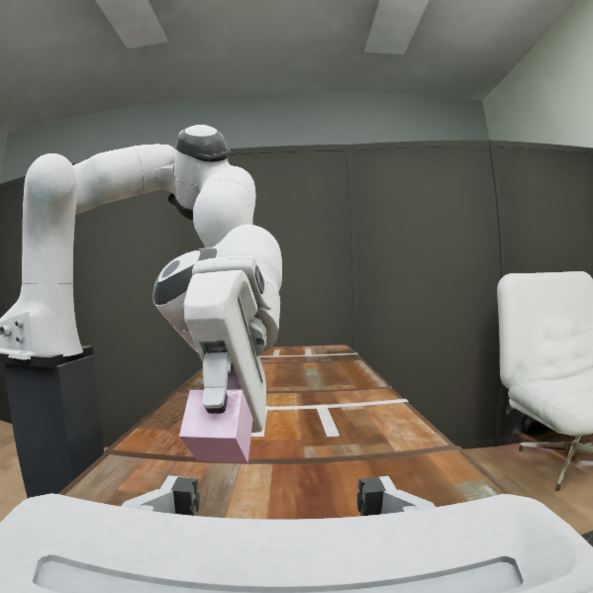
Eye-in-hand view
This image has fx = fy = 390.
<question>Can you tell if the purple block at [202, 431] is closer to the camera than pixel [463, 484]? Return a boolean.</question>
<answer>True</answer>
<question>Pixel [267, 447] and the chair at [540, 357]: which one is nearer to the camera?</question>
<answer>Pixel [267, 447]</answer>
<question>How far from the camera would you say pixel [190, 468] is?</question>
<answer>54.7 cm</answer>
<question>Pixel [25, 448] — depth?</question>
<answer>60.6 cm</answer>
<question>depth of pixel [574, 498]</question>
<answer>127.2 cm</answer>
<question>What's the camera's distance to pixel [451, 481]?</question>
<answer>47.3 cm</answer>
